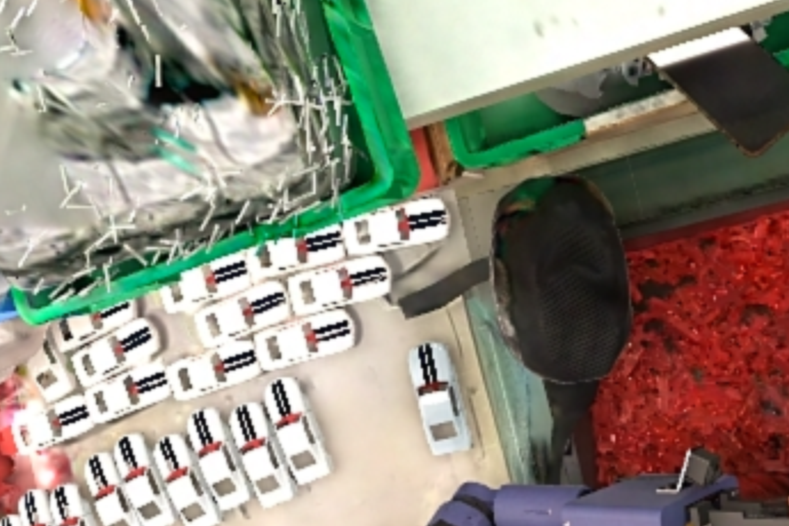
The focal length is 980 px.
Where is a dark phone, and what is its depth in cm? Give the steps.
Position in the image: (721, 90)
Edges: (701, 111), (763, 46)
Size in pixels = sqrt((763 - 701)^2 + (111 - 46)^2) = 90 px
Physical size ≈ 7.8 cm
Depth = focal length * physical size / size in pixels = 980 * 7.8 / 90 = 84.9 cm
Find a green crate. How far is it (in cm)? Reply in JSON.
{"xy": [396, 177], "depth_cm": 76.9}
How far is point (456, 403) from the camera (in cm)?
116.2
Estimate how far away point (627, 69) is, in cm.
94.6
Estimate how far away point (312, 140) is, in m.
0.699
